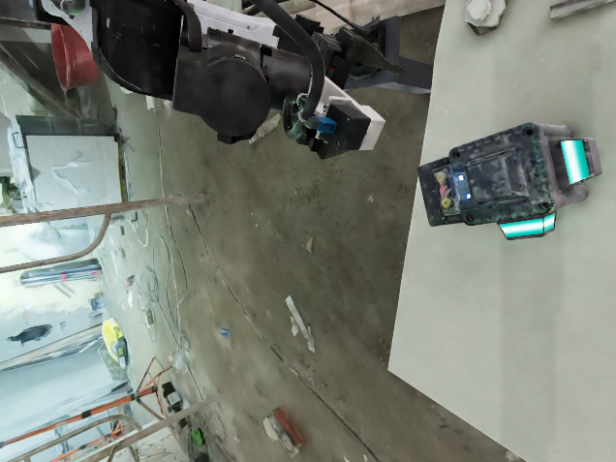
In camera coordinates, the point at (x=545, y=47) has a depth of three hundred fifty-four millimetres.
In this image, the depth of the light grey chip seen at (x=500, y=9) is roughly three hundred sixty-eight millimetres.
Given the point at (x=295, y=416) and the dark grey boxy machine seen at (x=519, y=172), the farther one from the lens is the point at (x=295, y=416).
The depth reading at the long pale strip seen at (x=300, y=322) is one thousand three hundred eighty-one millimetres.
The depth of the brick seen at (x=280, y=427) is one thousand five hundred seventy millimetres.
